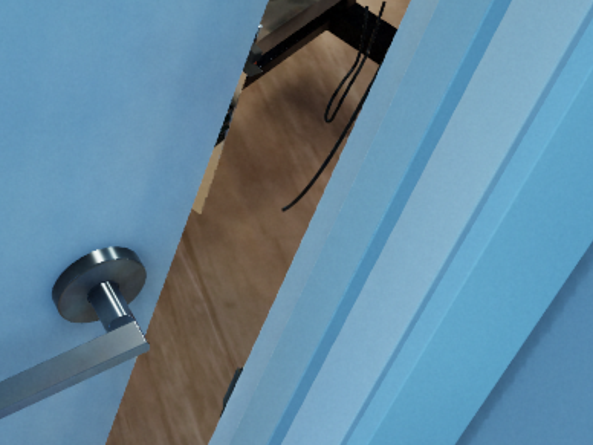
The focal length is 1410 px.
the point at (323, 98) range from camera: 107.1 inches
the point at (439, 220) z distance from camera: 26.9 inches
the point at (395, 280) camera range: 28.4 inches
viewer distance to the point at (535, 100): 24.1 inches
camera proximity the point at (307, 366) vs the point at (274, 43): the point at (307, 366)
